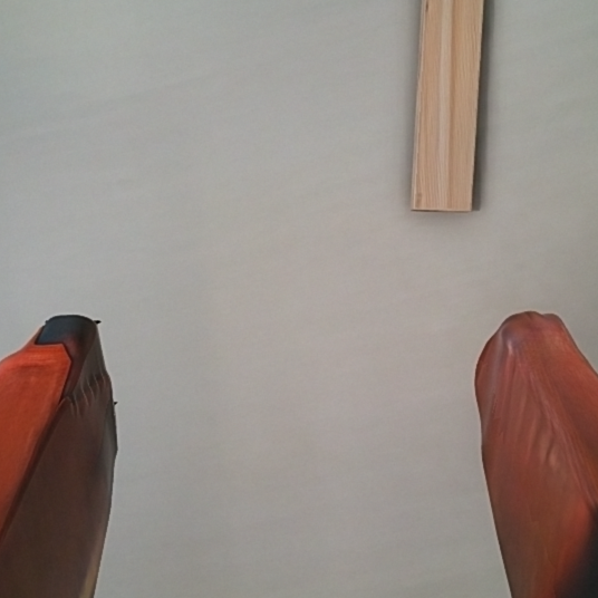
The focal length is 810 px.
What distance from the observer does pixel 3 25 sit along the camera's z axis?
0.790ft

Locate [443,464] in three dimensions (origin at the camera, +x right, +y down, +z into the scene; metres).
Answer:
(0.044, 0.050, 0.245)

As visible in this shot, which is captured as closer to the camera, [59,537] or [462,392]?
[59,537]

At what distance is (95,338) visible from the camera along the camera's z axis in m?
0.09

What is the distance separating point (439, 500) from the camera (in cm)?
24.5

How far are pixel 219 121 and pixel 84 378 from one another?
164mm

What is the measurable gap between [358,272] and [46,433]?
171mm

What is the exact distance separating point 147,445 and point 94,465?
15.7 centimetres

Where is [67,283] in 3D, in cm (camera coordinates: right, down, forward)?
(-7.1, -0.5, 24.4)

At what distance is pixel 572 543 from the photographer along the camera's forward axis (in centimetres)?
7.8

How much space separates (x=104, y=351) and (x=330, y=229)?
0.257 feet

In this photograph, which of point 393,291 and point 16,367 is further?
point 393,291

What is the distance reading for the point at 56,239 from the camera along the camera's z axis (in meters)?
0.24

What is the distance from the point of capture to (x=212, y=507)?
247 millimetres

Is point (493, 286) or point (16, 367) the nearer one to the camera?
point (16, 367)

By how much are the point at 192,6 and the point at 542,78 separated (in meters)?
0.11

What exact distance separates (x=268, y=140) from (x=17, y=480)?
0.593 ft

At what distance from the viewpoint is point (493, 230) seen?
24.1cm

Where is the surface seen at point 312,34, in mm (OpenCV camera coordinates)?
(4, -78, 240)

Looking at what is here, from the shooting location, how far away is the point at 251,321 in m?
0.24

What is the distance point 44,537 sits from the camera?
0.255ft
